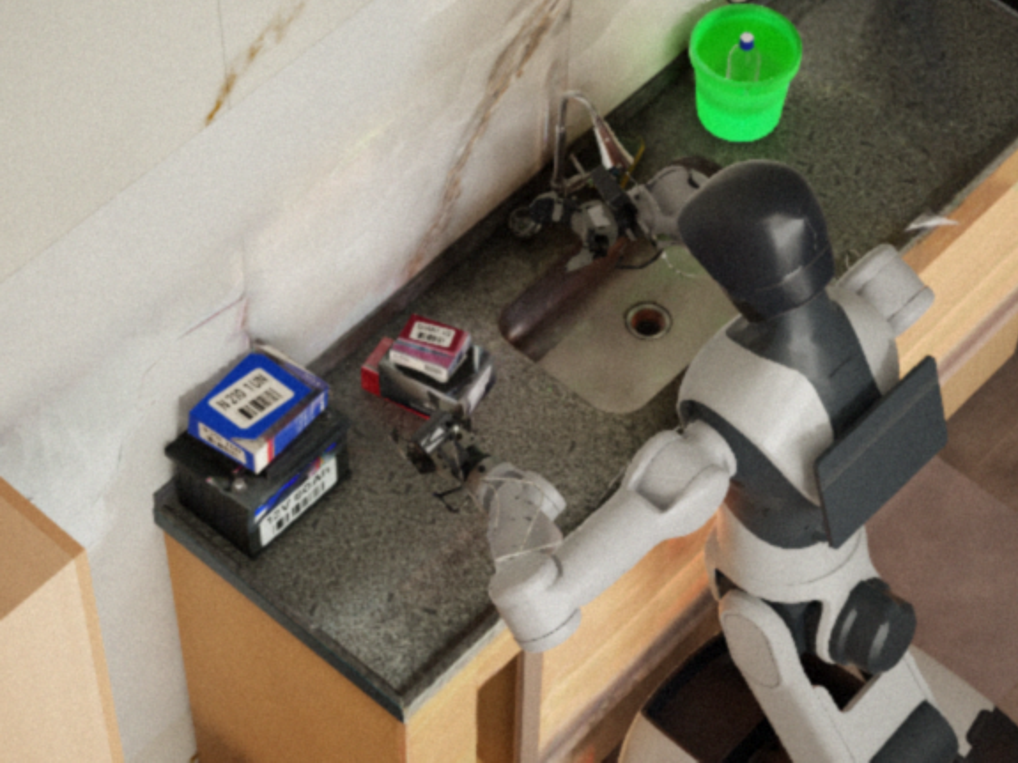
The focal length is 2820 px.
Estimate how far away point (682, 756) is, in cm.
478.7
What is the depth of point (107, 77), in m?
3.623
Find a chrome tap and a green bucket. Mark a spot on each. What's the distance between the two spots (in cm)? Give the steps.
Chrome tap: pixel (604, 137), depth ~ 450.6 cm
Green bucket: pixel (772, 30), depth ~ 489.1 cm
Difference in the image plane ~ 36.5 cm
Depth difference = 489.1 - 450.6 = 38.5 cm
Straight-line distance = sqrt(difference in the image plane**2 + depth difference**2) = sqrt(36.5**2 + 38.5**2) = 53.1 cm
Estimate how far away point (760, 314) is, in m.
3.966
